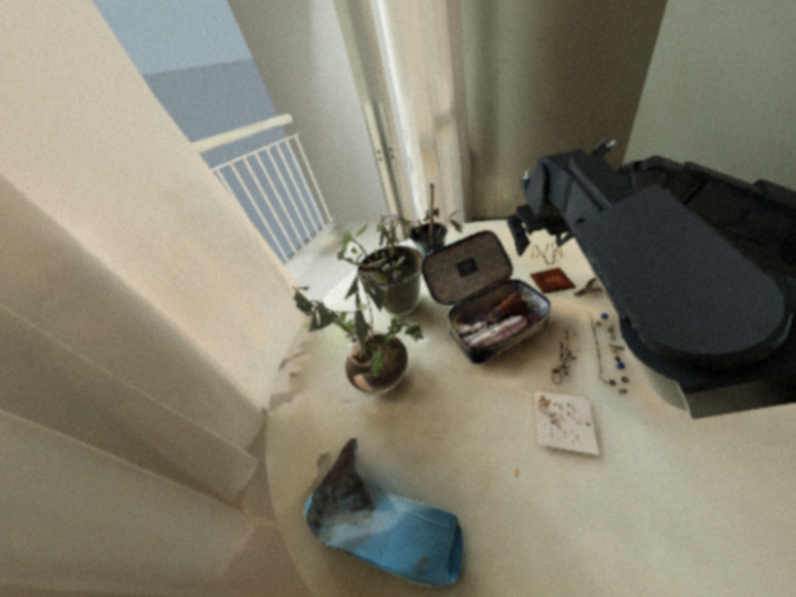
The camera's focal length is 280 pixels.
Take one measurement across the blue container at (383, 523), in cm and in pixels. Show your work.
Physical size ≈ 20.7 cm
Edges: (324, 478), (456, 579)
Apparent size = sqrt((456 - 324)^2 + (579 - 478)^2) = 166 px
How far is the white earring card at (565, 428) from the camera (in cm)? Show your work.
Physical size ≈ 8.1 cm
Edges: (563, 448), (570, 395)
Apparent size = sqrt((570 - 563)^2 + (448 - 395)^2) = 53 px
Distance from the camera = focal length * physical size / apparent size = 280 * 8.1 / 53 = 42.8 cm
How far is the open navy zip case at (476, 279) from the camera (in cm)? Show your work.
Physical size ≈ 24.5 cm
Edges: (454, 241), (514, 344)
Apparent size = sqrt((514 - 454)^2 + (344 - 241)^2) = 119 px
Distance from the camera = focal length * physical size / apparent size = 280 * 24.5 / 119 = 57.6 cm
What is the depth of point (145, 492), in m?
0.27
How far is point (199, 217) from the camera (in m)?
0.46
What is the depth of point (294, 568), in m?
0.49
